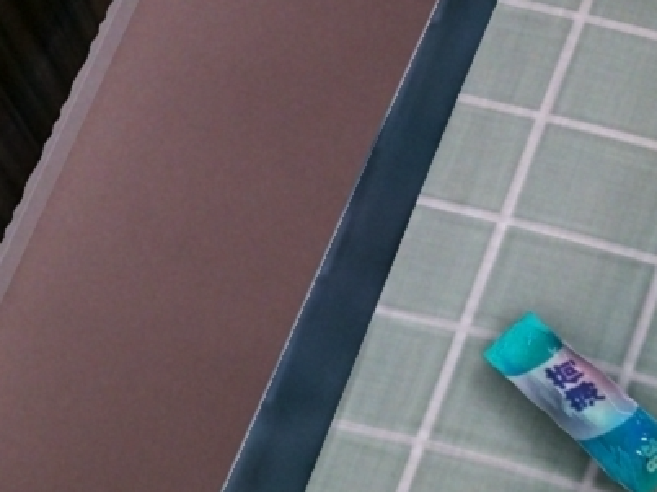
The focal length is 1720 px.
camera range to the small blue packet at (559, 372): 49.5 cm
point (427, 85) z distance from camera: 56.5 cm
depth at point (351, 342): 53.0 cm
